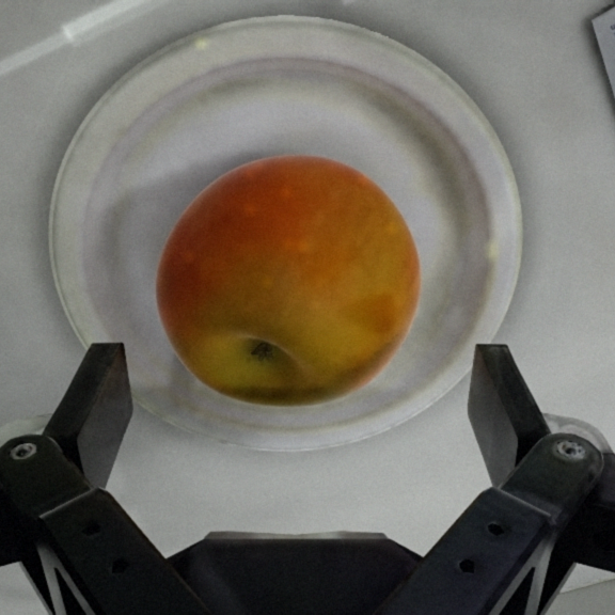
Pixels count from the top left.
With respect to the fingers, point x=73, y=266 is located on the left.
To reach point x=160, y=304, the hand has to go left.
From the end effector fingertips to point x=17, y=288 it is 4.6 inches.
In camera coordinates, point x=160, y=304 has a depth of 7.4 inches.
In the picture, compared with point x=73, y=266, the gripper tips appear lower.
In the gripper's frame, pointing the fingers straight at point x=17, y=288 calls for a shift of 3.9 inches to the left and 0.5 inches down.
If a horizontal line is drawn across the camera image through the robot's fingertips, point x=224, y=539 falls below it.
